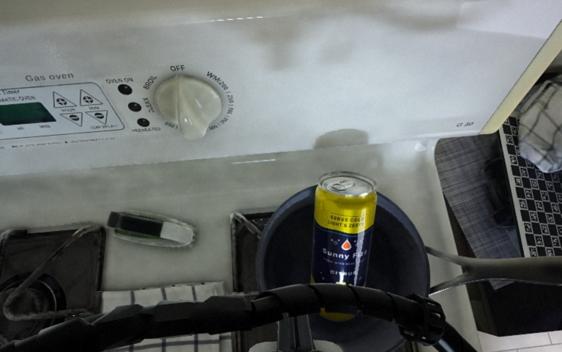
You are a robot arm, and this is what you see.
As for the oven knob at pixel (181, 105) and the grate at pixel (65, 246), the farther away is the grate.
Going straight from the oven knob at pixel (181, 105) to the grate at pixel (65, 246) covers 0.29 meters.
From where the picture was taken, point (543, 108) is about 0.60 meters away.
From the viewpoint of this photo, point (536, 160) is 0.57 meters away.
